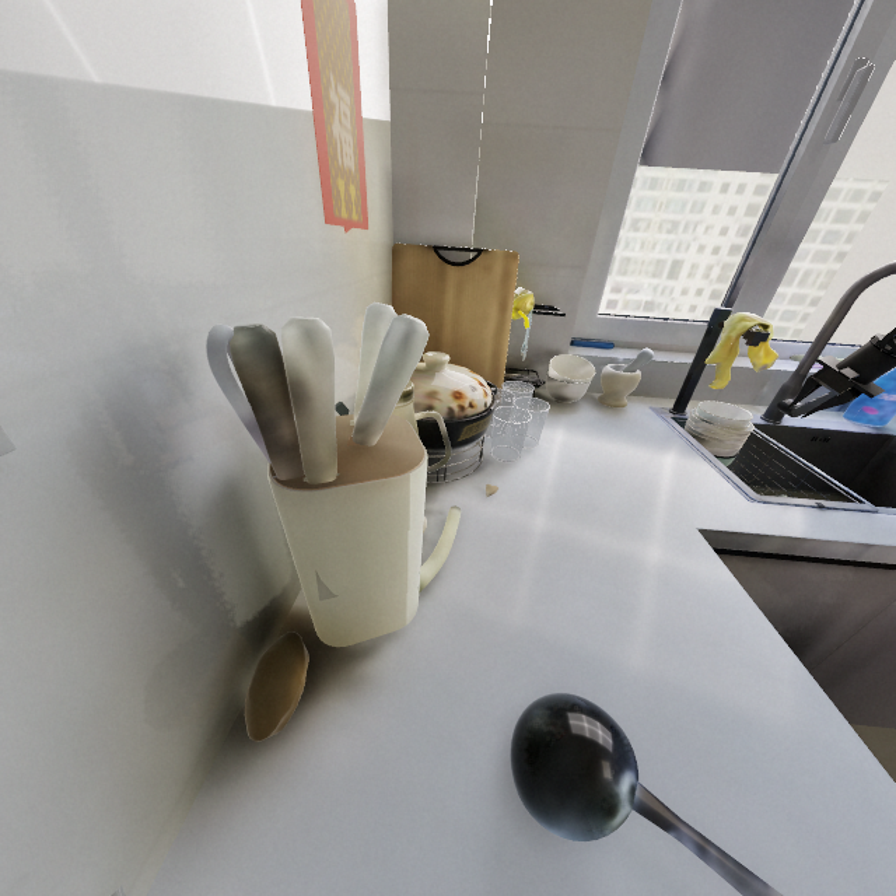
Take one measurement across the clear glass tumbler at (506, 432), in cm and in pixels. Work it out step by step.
Real size ≈ 11.8 cm
Endpoints: (499, 460), (514, 407)
Size in pixels = sqrt((514 - 499)^2 + (460 - 407)^2) = 55 px
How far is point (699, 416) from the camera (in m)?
0.854
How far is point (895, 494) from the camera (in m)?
0.921
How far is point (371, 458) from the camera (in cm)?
28.6
